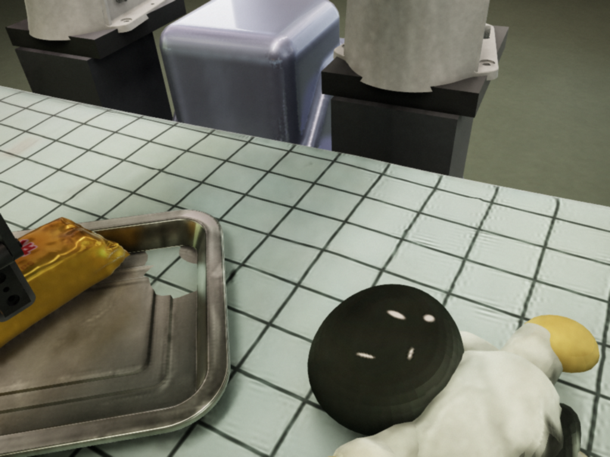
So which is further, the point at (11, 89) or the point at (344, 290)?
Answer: point at (11, 89)
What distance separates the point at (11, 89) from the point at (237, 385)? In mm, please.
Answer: 529
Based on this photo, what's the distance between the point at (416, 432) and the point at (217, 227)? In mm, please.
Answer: 209
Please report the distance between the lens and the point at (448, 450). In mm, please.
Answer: 199
